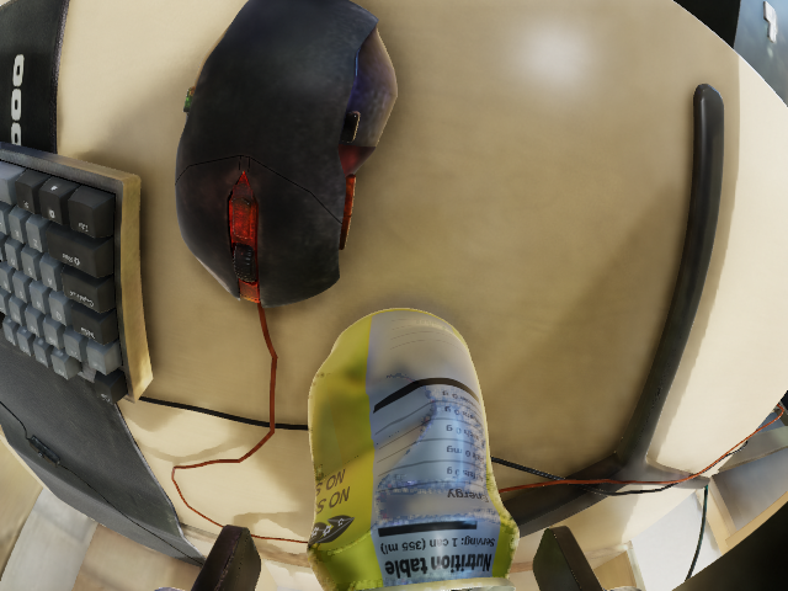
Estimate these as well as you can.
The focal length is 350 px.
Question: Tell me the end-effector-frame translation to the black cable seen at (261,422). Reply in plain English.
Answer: Shift 0.084m to the left, 0.025m down and 0.102m forward.

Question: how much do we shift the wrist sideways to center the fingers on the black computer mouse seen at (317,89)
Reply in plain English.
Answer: 0.021m to the left.

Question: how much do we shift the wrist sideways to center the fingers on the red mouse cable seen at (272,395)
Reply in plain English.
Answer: 0.066m to the left.

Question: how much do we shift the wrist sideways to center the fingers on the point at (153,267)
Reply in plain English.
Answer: 0.122m to the left.

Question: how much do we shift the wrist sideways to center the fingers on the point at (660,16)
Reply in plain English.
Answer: 0.110m to the right.

